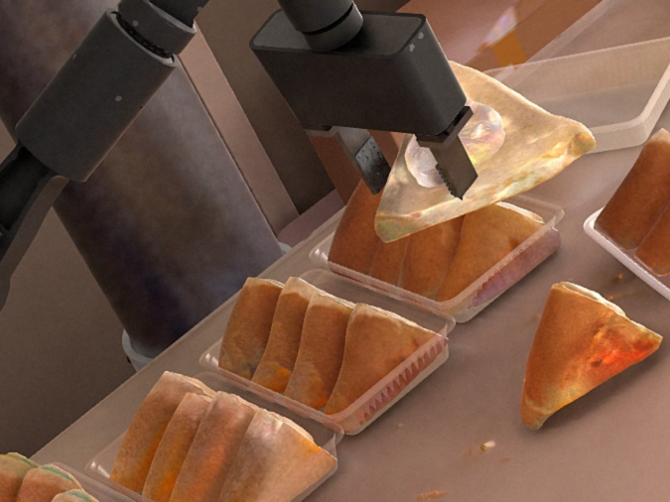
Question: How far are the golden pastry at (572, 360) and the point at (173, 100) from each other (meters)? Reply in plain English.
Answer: approx 0.56 m

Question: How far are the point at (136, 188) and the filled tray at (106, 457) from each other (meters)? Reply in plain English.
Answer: approx 0.30 m

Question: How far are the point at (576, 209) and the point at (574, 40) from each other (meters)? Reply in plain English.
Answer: approx 0.30 m

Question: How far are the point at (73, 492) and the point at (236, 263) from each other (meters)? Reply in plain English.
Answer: approx 0.43 m

